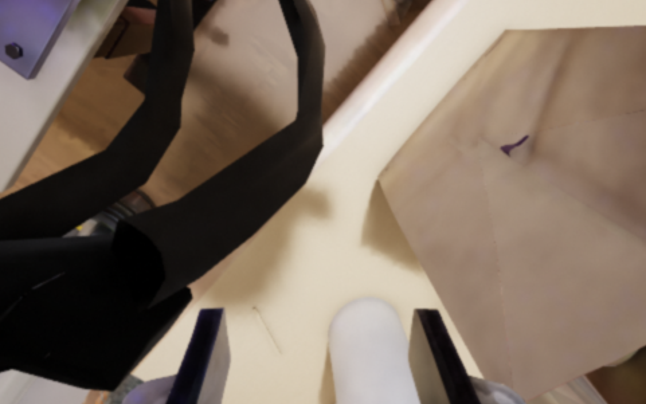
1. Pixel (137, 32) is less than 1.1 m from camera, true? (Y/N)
Y
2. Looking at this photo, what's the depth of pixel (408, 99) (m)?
0.510 m
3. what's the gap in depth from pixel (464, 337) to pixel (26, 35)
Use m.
0.164 m
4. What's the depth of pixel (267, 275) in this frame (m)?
0.593 m
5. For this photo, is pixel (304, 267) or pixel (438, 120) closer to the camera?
pixel (438, 120)
